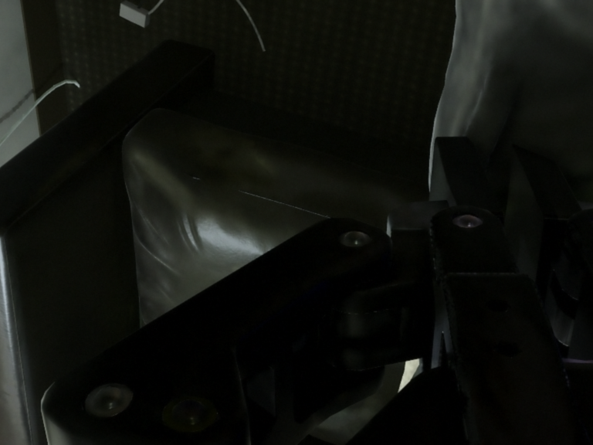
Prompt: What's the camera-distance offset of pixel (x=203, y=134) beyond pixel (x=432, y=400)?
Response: 1.13 m

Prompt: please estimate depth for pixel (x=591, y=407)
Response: 0.09 m

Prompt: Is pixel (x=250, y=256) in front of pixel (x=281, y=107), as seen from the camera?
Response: yes

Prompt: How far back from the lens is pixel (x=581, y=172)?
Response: 0.15 m

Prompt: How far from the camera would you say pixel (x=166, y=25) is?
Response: 1.57 m

